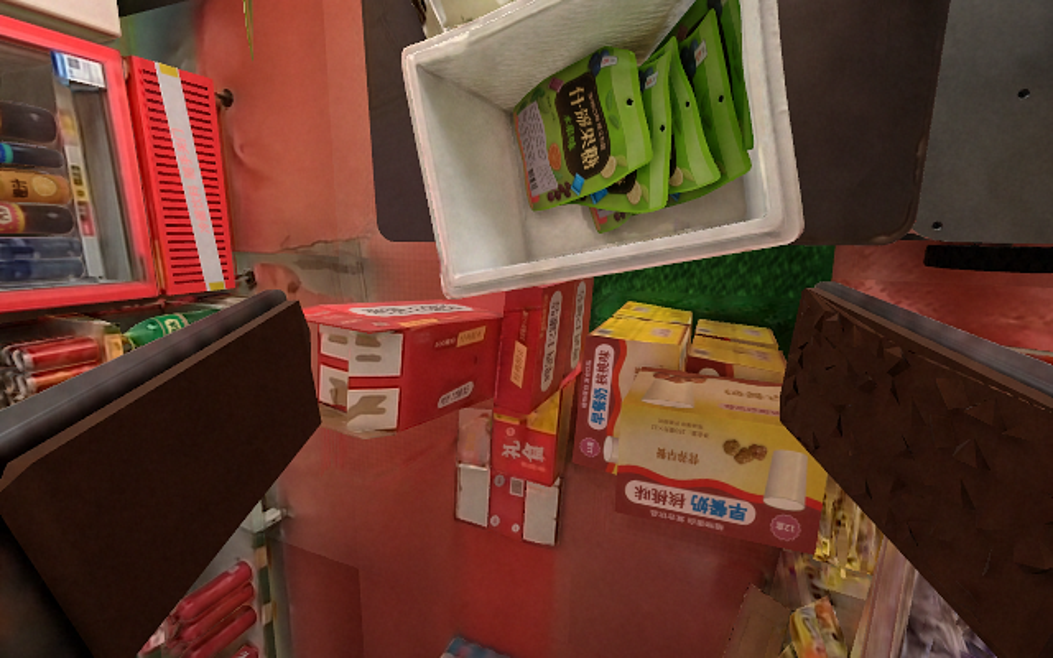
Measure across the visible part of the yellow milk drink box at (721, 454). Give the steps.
Actual size ≈ 24.8 cm
Edge pixels: (710, 532), (733, 378)
Size in the image = √((733 − 710)² + (532 − 378)²) = 156 px
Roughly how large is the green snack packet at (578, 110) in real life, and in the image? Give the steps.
Actual size ≈ 11.8 cm
Edge pixels: (570, 65), (593, 192)
Size in the image = √((593 − 570)² + (192 − 65)²) = 129 px
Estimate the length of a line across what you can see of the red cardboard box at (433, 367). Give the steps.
Actual size ≈ 33.5 cm
Edge pixels: (317, 373), (498, 364)
Size in the image = √((498 − 317)² + (373 − 364)²) = 181 px
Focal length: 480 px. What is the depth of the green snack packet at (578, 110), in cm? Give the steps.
Distance from the camera = focal length × actual size / size in the image = 480 × 11.8 / 129 = 43.9 cm
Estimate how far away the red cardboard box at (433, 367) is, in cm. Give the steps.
Distance from the camera = focal length × actual size / size in the image = 480 × 33.5 / 181 = 88.8 cm
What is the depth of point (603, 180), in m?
0.431
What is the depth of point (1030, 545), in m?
0.043
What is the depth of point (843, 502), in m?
0.680
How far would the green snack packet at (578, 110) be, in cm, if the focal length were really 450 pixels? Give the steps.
Distance from the camera = focal length × actual size / size in the image = 450 × 11.8 / 129 = 41.2 cm
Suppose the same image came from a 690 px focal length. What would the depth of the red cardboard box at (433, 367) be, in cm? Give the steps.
Distance from the camera = focal length × actual size / size in the image = 690 × 33.5 / 181 = 127.7 cm
